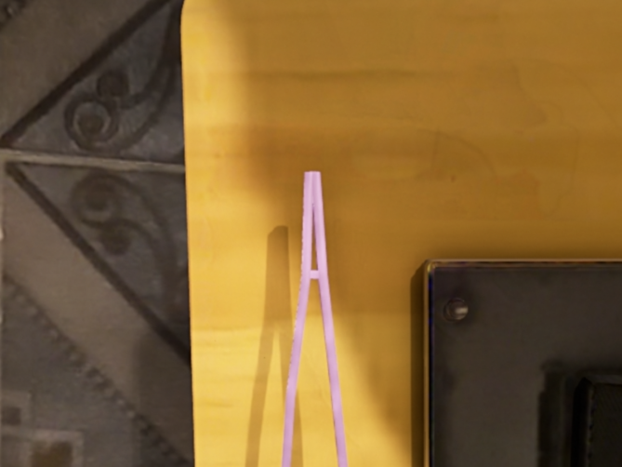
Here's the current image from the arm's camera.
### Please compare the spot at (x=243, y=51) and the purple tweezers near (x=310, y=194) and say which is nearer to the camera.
purple tweezers near (x=310, y=194)

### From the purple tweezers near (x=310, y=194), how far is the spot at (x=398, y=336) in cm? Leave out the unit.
5.5

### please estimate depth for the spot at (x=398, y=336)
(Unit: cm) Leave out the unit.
18.6

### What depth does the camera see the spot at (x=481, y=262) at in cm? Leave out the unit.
17.3

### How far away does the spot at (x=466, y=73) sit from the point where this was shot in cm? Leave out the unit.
18.2

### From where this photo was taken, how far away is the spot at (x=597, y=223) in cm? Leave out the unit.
18.4

